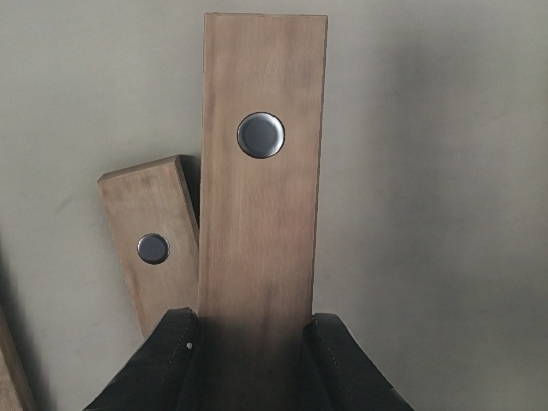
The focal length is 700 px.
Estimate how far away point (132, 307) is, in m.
0.163
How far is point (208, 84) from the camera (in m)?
0.103
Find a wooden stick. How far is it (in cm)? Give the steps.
Location: (259, 341)
Edge pixels: (200, 211), (316, 214)
Span in pixels = sqrt((316 - 200)**2 + (214 - 211)**2) = 116 px
Actual span ~ 1.8 cm
Depth = focal length * actual span / span in pixels = 700 * 1.8 / 116 = 10.9 cm
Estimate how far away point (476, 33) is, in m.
0.145
